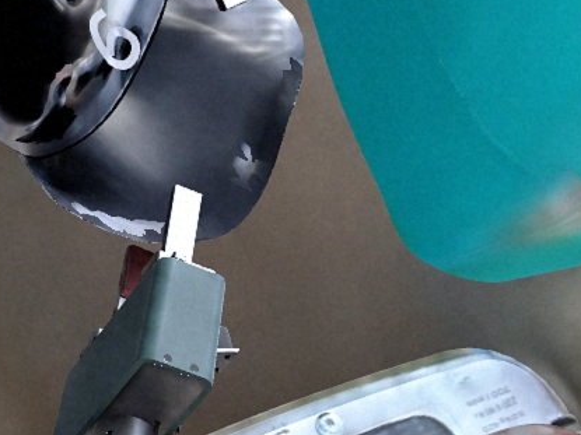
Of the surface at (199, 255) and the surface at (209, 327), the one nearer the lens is the surface at (209, 327).
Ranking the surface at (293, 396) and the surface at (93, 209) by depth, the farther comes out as the surface at (293, 396).
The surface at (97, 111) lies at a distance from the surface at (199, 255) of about 0.7 meters.
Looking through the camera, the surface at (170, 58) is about 1.6 meters away.
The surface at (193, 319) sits 1.4 meters from the camera.
